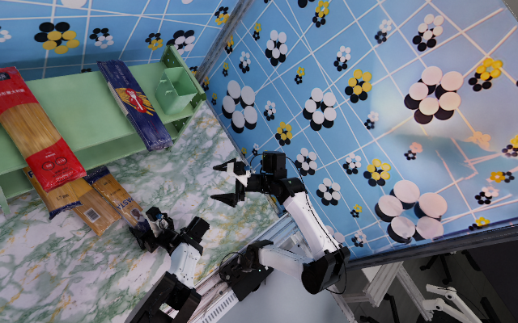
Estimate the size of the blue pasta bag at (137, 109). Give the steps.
True size ≈ 27.2 cm
Edge pixels: (107, 60), (162, 149)
Size in pixels = sqrt((162 - 107)^2 + (149 - 60)^2) = 105 px
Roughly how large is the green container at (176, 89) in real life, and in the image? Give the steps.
True size ≈ 11.3 cm
Edge pixels: (163, 71), (184, 108)
Size in pixels = sqrt((184 - 163)^2 + (108 - 71)^2) = 43 px
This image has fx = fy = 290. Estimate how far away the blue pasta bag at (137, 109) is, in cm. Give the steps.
Distance from the camera = focal length * true size / size in pixels = 290 * 27.2 / 105 = 75.1 cm
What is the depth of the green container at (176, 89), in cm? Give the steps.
Distance from the camera = focal length * true size / size in pixels = 290 * 11.3 / 43 = 76.2 cm
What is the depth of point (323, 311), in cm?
116.6
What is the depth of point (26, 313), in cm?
70.5
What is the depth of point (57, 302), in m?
0.744
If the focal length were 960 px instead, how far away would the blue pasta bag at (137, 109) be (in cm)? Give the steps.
Distance from the camera = focal length * true size / size in pixels = 960 * 27.2 / 105 = 248.7 cm
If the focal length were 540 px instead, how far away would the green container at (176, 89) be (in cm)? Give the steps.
Distance from the camera = focal length * true size / size in pixels = 540 * 11.3 / 43 = 141.9 cm
